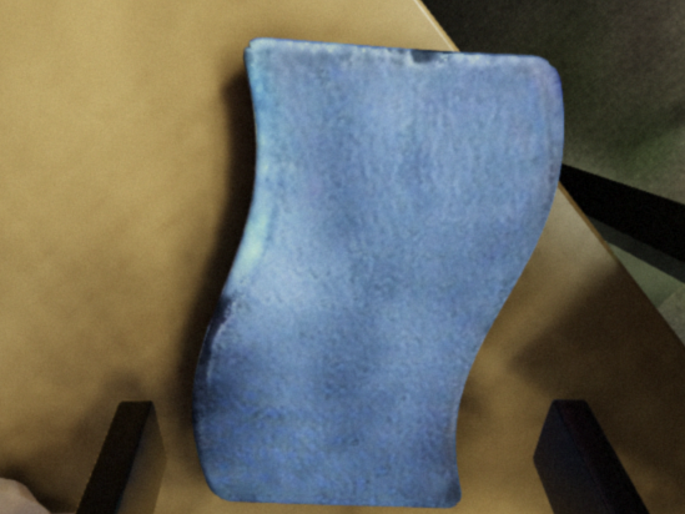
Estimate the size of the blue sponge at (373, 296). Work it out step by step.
Physical span ≈ 10.4 cm
Endpoints: (342, 505), (411, 48)
Apparent span = sqrt((411 - 342)^2 + (505 - 48)^2) = 462 px
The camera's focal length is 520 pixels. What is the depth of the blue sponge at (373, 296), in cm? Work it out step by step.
Depth = focal length * physical span / apparent span = 520 * 10.4 / 462 = 11.7 cm
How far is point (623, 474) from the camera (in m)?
0.096
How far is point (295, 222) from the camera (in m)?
0.107
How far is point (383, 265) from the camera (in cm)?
10.9
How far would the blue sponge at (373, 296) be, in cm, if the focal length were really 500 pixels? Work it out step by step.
Depth = focal length * physical span / apparent span = 500 * 10.4 / 462 = 11.3 cm
